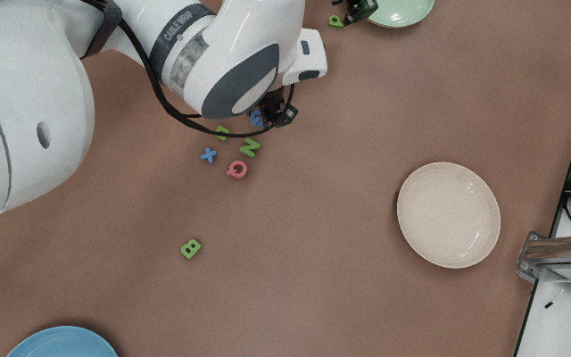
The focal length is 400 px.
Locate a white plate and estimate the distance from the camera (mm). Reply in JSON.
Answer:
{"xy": [446, 219], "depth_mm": 753}

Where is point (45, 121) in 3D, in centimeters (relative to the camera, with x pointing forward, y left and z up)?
(21.9, 13.3, 3.1)

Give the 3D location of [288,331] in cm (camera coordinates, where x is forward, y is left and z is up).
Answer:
(67.9, -0.5, -26.3)

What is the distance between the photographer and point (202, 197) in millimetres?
725

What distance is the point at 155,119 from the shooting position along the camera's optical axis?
756mm

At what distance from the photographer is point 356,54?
0.836 metres

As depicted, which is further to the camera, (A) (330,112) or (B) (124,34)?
(A) (330,112)

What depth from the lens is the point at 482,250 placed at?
0.732 meters

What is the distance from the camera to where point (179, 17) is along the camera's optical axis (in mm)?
395

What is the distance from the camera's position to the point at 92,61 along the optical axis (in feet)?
2.540

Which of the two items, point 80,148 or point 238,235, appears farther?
point 238,235

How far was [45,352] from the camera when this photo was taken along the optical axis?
63.2cm

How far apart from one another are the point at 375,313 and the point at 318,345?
0.375ft

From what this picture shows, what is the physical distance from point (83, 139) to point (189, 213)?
0.477 m

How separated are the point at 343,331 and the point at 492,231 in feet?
1.104

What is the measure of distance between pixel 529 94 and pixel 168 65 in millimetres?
789

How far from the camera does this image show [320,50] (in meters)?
0.542

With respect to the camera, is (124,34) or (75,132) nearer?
(75,132)
